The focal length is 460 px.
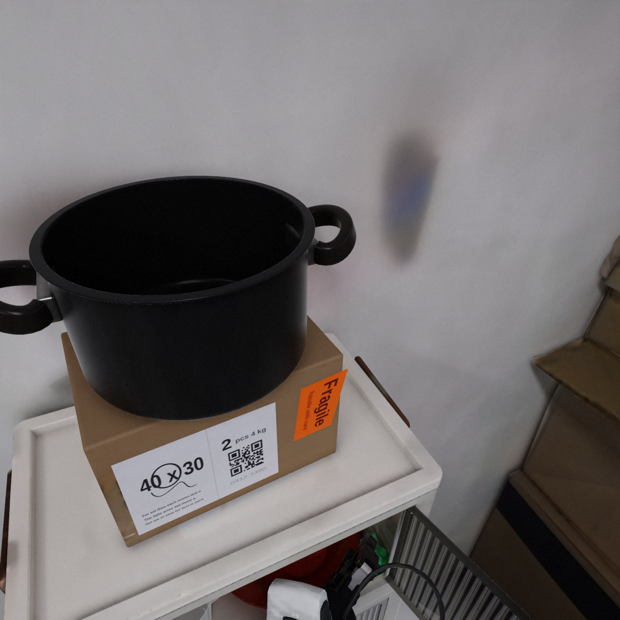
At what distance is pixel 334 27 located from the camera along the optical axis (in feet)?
1.698

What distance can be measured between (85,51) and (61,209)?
0.502 ft

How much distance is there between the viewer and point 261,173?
1.896 ft

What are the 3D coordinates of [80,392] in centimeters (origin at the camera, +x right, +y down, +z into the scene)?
(-21.7, 7.8, 43.6)

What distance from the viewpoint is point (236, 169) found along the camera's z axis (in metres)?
0.562

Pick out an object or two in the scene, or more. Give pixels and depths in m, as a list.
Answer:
- black cooking pot (140, 296): 0.322 m

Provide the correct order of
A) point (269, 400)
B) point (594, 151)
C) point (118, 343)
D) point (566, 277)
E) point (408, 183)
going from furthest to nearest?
1. point (566, 277)
2. point (594, 151)
3. point (408, 183)
4. point (269, 400)
5. point (118, 343)

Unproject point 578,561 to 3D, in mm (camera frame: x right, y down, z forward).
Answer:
(749, 701, 1287)

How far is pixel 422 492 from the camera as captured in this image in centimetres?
54.5

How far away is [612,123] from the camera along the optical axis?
2.596 feet

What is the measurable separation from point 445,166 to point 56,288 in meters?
0.561

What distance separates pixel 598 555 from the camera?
1272 mm

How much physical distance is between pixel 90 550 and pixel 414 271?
605 millimetres

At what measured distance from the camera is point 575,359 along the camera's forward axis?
3.631 ft

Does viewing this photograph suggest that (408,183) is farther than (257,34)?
Yes

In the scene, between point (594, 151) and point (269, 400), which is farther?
point (594, 151)

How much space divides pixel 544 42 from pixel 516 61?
0.157 feet

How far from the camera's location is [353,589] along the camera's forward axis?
0.568 meters
